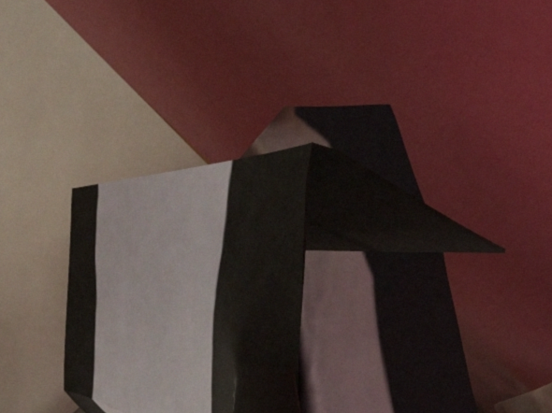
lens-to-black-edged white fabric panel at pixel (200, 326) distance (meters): 0.114
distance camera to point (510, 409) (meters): 0.490
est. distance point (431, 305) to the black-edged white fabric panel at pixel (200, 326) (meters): 0.104
